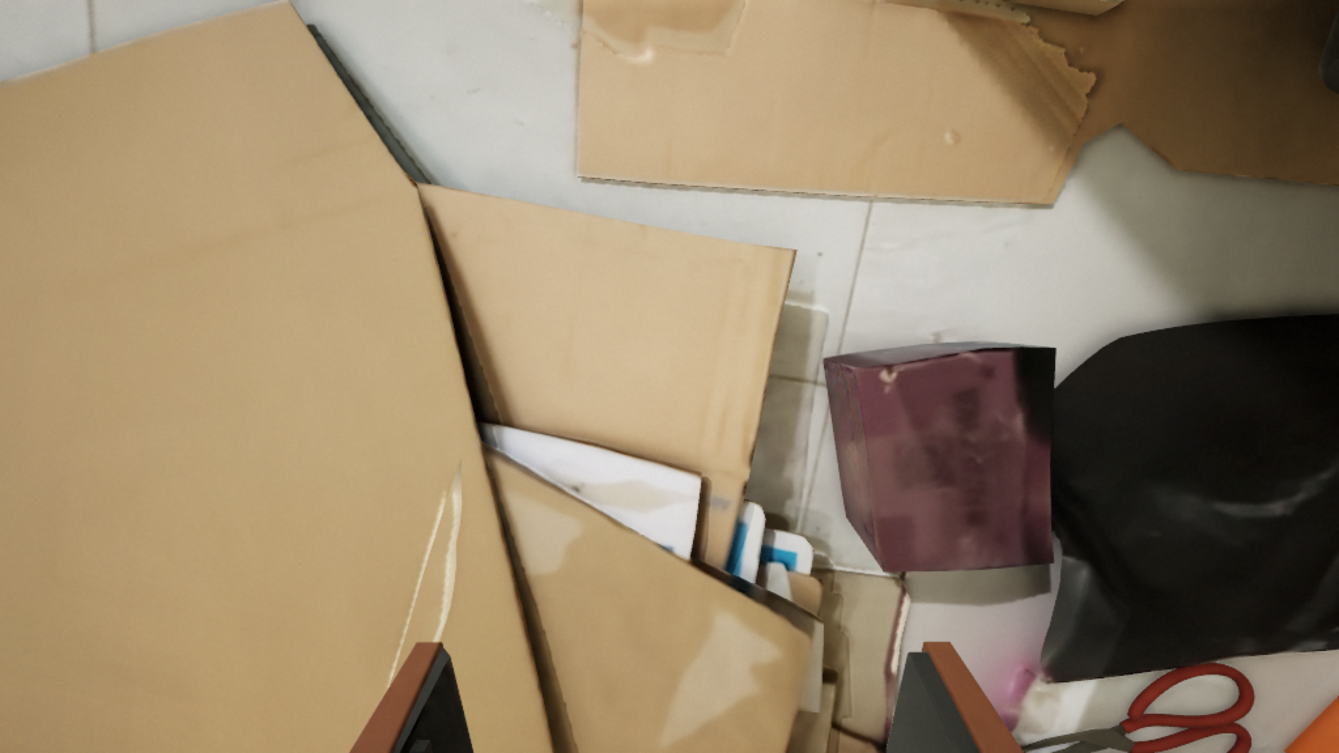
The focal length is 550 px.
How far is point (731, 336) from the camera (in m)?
0.336
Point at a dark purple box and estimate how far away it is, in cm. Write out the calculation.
Pixel: (960, 468)
Edge pixels: (939, 342), (943, 571)
Size in pixels = sqrt((943 - 939)^2 + (571 - 342)^2) = 229 px
Real size: about 14.1 cm
Distance from the camera = focal length * real size / size in pixels = 550 * 14.1 / 229 = 33.9 cm
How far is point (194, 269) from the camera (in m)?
0.337
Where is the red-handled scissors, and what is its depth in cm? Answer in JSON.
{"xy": [1148, 694], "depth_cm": 45.4}
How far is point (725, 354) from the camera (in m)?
0.336
